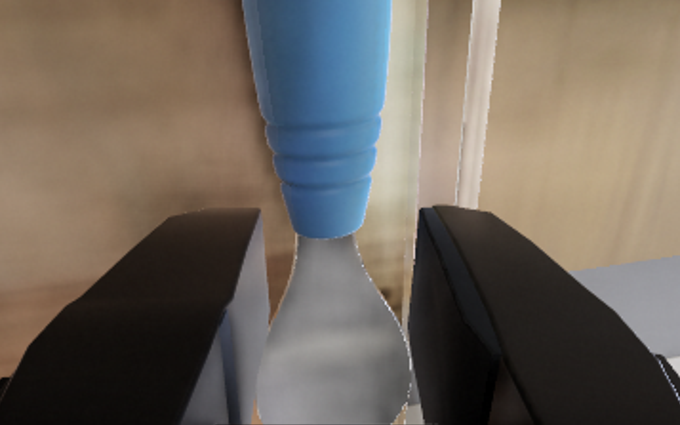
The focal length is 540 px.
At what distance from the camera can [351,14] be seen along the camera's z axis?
0.237 feet

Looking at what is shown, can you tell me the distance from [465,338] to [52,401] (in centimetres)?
3.6

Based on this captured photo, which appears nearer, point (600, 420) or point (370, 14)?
point (600, 420)

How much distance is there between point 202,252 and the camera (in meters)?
0.07

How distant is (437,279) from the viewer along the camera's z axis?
0.211ft

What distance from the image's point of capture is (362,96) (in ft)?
0.26

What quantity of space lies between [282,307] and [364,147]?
3.4 centimetres

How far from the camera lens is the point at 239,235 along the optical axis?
0.232 ft

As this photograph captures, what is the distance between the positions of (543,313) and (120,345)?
3.9 centimetres

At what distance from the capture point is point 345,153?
0.271ft

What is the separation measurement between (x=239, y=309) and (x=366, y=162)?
0.04 m

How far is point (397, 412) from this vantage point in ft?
0.37

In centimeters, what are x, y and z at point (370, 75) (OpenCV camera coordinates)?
(0.4, -2.0, 7.8)

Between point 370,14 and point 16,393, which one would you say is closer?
point 16,393

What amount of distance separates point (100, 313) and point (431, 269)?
38mm

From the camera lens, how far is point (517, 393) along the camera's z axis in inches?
1.74

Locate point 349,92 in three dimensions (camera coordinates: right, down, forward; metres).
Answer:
(0.001, -0.017, 0.077)

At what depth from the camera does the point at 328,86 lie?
76 mm

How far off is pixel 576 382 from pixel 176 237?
0.160ft

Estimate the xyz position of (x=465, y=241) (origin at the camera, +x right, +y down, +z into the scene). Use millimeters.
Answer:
(15, 3, 66)
